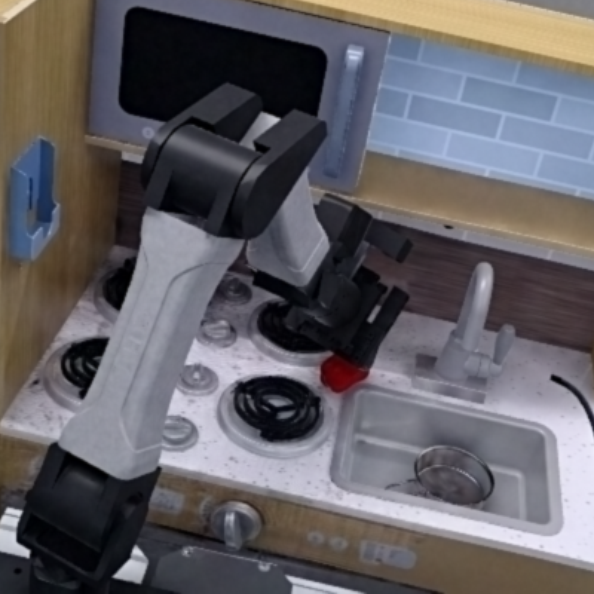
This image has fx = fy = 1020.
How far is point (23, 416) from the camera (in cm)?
109.5
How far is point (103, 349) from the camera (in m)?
1.18
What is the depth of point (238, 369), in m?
1.23
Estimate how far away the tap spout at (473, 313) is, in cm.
115.8
